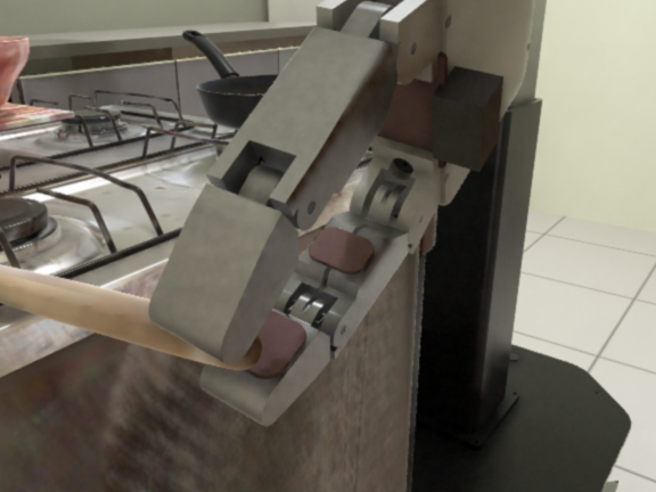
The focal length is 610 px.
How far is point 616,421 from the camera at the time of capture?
1043mm

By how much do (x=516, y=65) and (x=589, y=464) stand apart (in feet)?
2.531

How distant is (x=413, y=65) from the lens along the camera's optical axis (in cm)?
25.0

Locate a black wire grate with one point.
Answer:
[101,223]

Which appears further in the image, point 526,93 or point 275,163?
point 526,93

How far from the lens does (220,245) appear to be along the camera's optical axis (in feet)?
0.674

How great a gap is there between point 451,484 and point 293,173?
2.672 ft

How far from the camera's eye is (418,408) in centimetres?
103.6

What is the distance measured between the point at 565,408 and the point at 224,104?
859mm

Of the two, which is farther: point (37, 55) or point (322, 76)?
point (37, 55)

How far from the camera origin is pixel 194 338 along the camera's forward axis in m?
0.204

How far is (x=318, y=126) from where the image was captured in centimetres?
21.4

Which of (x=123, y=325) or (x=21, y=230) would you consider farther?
(x=21, y=230)

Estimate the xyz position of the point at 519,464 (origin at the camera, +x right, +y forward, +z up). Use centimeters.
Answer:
(29.1, 94.6, -33.1)

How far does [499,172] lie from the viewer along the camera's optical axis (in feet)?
2.732

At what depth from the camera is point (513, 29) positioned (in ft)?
1.138

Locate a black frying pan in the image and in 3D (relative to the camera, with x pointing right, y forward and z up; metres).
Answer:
(229, 100), at (-0.079, 0.487, 0.116)

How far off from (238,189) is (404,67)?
0.083m

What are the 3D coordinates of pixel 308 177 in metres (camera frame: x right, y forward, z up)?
(-0.007, 0.206, 0.023)
